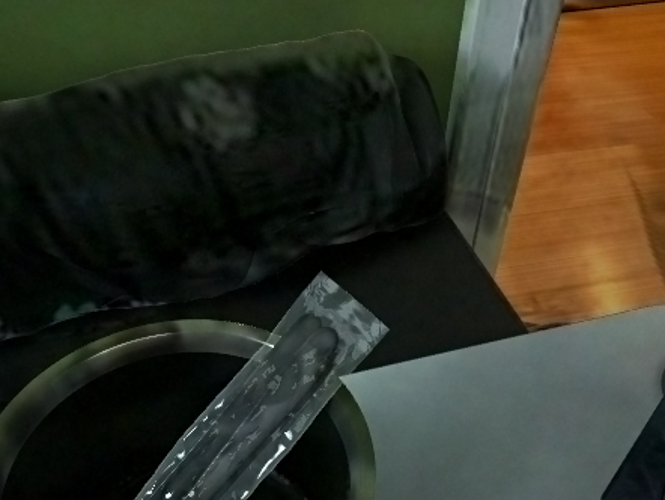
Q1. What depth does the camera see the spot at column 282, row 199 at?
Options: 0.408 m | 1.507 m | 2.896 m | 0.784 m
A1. 0.784 m

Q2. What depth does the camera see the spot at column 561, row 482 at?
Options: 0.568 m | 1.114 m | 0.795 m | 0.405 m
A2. 0.405 m

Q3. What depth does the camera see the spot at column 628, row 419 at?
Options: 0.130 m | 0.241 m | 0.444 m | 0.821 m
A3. 0.444 m

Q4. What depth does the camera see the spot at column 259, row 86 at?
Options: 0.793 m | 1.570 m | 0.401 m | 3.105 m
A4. 0.793 m

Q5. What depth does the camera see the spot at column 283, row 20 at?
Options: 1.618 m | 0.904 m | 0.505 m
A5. 0.904 m

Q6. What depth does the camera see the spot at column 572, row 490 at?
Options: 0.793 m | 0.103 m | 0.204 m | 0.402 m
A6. 0.402 m

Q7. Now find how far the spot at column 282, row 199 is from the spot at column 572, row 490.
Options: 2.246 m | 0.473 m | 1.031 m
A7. 0.473 m

